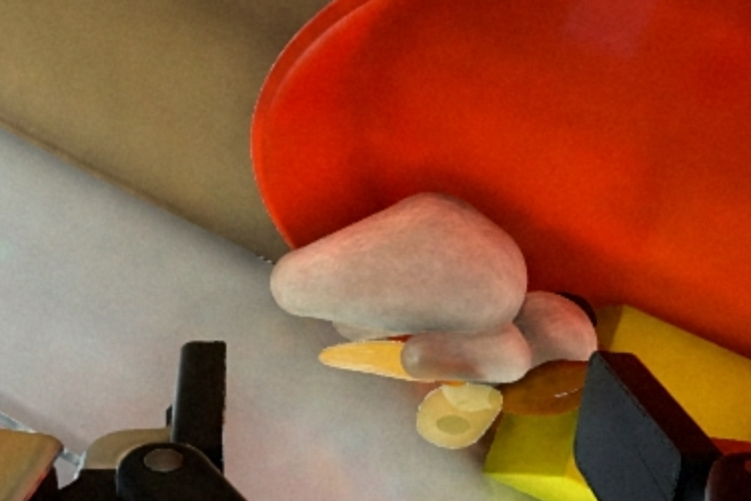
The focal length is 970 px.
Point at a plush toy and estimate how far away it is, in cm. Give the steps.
Pixel: (371, 267)
Opposite edges: (337, 230), (550, 414)
Apparent span = √((550 - 337)² + (414 - 230)²) = 281 px
Actual span ≈ 5.8 cm
Distance = focal length · actual span / apparent span = 970 · 5.8 / 281 = 20.0 cm
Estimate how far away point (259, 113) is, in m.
0.157
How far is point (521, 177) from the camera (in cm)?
18.0
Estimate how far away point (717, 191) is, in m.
0.160
